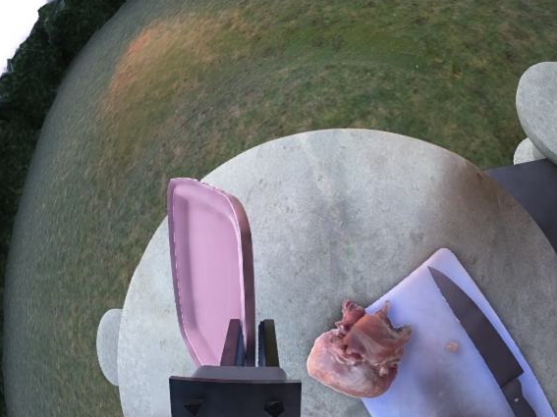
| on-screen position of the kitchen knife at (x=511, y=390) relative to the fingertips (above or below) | Below |
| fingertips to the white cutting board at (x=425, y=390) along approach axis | 2.5 inches |
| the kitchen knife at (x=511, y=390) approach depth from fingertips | 0.2 inches |
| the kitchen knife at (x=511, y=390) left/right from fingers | Right by 10.7 inches |
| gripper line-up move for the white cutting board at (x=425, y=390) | Right by 7.6 inches, down by 5.6 inches |
